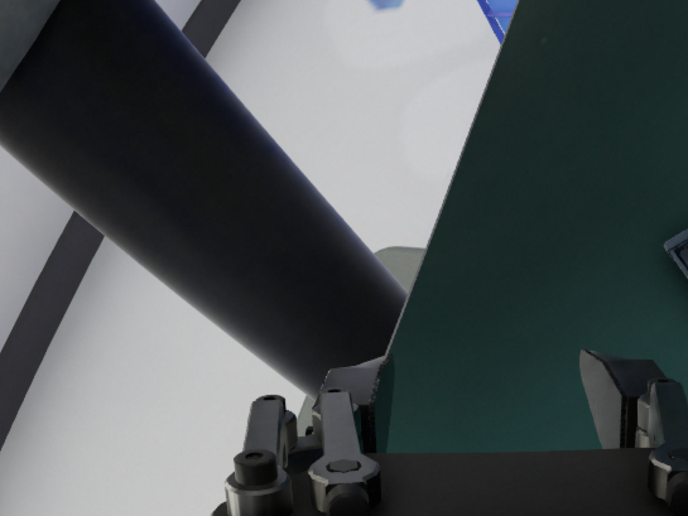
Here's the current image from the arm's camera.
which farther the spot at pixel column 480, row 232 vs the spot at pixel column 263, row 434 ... spot at pixel column 480, row 232
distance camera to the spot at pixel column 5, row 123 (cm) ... 43.4
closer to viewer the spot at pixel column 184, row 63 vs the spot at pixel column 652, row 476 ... spot at pixel column 652, row 476
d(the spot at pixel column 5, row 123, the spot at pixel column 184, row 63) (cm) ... 11.2
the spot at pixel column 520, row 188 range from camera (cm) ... 44.9
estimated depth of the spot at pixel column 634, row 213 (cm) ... 40.3
